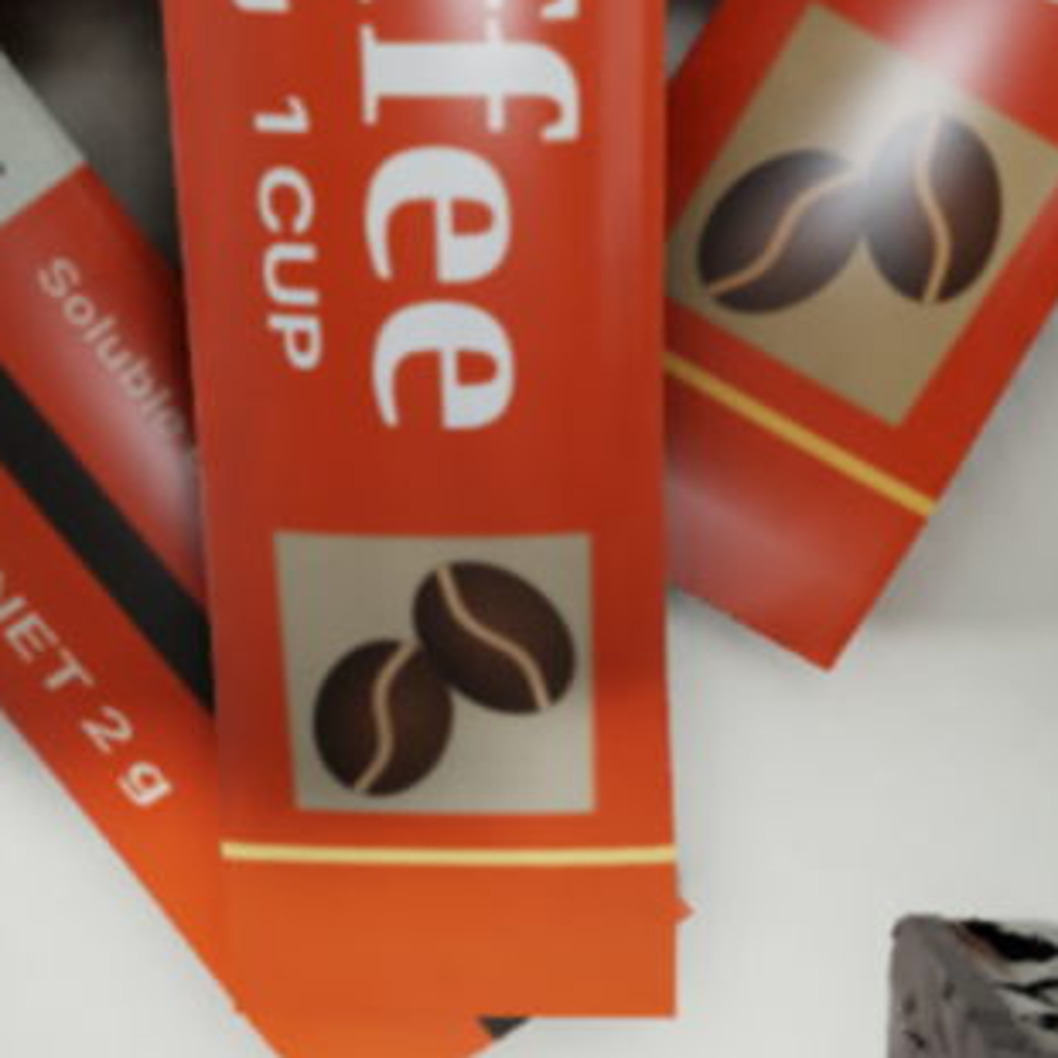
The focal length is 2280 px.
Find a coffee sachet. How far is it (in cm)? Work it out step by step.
Position in the image: (482, 124)
Edge pixels: (188, 317), (661, 317)
Size in pixels = 661 - 188 = 473 px
Real size ≈ 2.3 cm
Depth = focal length * real size / size in pixels = 2280 * 2.3 / 473 = 11.1 cm
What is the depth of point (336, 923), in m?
0.127
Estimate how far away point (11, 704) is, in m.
0.126
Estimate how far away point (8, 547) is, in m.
0.123
